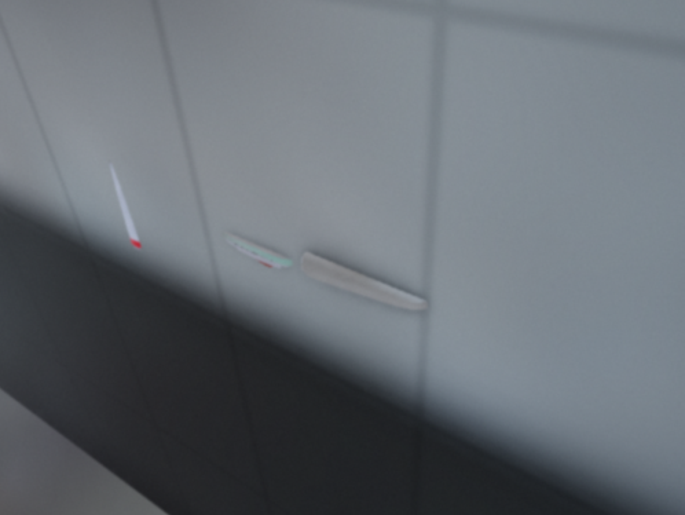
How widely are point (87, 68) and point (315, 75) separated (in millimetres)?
305

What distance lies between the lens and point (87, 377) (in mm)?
1219

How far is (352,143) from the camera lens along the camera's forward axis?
1.539ft

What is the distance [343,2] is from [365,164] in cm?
12.2

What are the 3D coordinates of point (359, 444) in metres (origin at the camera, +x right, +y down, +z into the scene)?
(0.021, 0.223, 0.722)

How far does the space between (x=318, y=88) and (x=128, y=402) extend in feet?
2.916

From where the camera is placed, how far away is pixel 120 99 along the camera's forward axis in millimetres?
624

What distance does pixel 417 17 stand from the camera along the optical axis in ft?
1.242

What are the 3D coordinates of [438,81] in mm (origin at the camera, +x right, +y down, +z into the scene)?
(64, -117, 395)

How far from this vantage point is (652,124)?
329mm

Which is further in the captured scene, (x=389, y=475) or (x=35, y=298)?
(x=35, y=298)

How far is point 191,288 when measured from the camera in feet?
2.480

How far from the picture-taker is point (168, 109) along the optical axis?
58.5 centimetres

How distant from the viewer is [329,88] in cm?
45.3

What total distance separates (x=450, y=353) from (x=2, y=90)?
64.3cm

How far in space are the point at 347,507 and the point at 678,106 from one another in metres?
0.698

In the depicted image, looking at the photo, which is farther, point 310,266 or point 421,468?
point 421,468

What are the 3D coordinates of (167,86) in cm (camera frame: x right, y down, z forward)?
(-16.4, -16.1, 56.6)

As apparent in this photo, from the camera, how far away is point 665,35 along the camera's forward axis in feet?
0.991

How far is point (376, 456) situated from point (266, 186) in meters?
0.357

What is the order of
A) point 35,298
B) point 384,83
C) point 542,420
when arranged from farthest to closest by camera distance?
point 35,298 > point 542,420 > point 384,83

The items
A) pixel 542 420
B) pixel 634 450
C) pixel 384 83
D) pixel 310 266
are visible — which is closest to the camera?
pixel 384 83

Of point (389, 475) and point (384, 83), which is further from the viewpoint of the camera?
point (389, 475)
